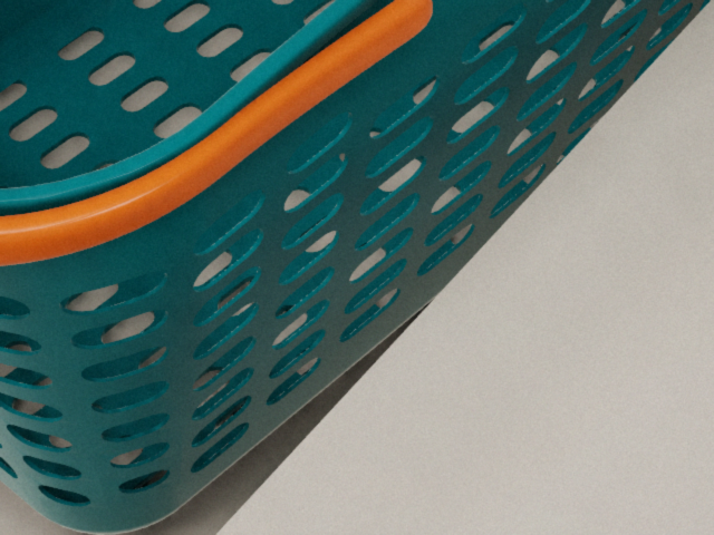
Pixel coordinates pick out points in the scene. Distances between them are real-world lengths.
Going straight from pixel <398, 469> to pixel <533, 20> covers 0.149 m.
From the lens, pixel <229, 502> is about 0.614 m away.
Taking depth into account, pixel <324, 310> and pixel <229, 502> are 0.079 m apart.
